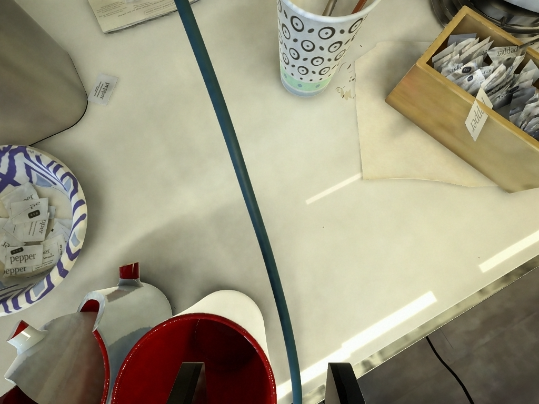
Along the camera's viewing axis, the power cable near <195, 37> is 14.6 centimetres out.
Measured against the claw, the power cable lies left.
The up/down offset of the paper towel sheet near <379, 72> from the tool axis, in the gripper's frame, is 16.2 centimetres up.
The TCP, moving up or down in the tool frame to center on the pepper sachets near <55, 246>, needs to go 2.3 centimetres down.
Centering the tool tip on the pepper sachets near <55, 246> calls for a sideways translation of 21.9 centimetres to the left.
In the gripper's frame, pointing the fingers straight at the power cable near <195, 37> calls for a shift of 4.5 centimetres to the left and 14.5 centimetres up.
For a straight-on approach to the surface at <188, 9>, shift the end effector 4.9 centimetres to the left and 16.0 centimetres up.
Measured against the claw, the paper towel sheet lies right.
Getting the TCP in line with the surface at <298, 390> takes 2.6 centimetres to the right and 12.5 centimetres down.
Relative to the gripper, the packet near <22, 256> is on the left.
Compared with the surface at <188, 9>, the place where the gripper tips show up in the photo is lower.
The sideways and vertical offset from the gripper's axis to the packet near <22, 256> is 24.8 centimetres to the left and 3.1 centimetres down.
